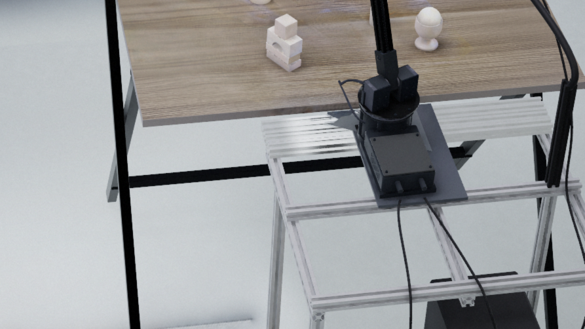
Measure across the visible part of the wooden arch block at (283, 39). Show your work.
True size ≈ 7.1 cm
Edge pixels: (268, 28), (300, 52)
Size in the image = √((300 − 268)² + (52 − 28)²) = 40 px
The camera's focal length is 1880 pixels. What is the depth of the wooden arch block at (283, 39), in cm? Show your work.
Distance = focal length × true size / size in the image = 1880 × 7.1 / 40 = 333.7 cm
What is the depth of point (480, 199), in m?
3.114
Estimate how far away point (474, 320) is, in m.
3.225
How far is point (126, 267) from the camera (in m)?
3.567
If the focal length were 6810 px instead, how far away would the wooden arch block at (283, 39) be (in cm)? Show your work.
Distance = focal length × true size / size in the image = 6810 × 7.1 / 40 = 1208.8 cm
